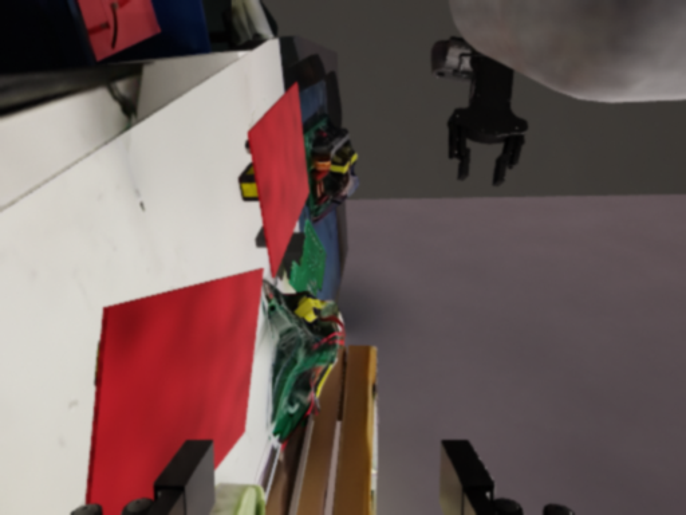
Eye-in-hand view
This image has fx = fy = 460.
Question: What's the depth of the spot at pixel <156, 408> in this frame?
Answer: 19.9 centimetres.

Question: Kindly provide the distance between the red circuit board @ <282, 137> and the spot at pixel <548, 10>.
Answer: 31.7 centimetres.

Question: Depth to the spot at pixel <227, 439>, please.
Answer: 30.2 centimetres.

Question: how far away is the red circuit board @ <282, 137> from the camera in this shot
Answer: 41.2 centimetres.

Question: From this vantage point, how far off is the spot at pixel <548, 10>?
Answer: 11.7 centimetres.

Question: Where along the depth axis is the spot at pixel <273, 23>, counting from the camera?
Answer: 97.3 centimetres.

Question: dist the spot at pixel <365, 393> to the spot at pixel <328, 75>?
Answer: 70.5 centimetres.

